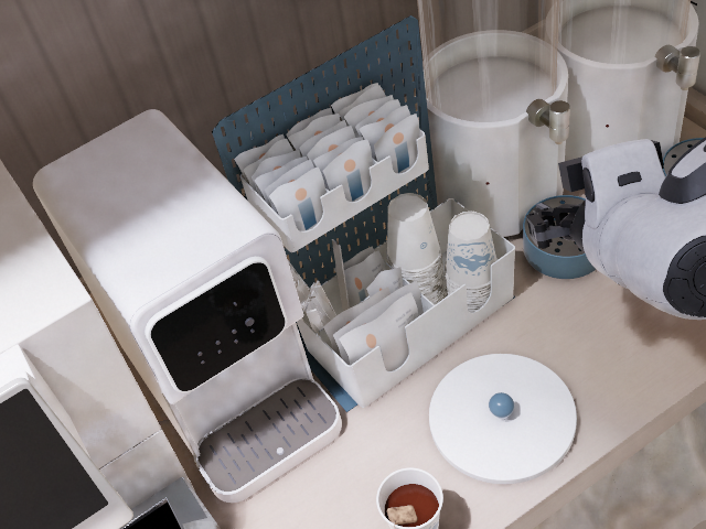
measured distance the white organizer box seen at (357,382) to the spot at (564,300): 0.33 metres
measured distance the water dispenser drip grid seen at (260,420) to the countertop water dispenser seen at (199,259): 0.32 metres
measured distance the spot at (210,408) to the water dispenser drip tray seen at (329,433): 0.16 metres
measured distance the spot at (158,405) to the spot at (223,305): 0.36 metres
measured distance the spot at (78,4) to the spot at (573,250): 0.73 metres
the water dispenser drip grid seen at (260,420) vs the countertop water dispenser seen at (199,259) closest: The countertop water dispenser
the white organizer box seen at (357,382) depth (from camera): 1.19 metres
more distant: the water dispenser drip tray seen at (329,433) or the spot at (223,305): The water dispenser drip tray seen at (329,433)
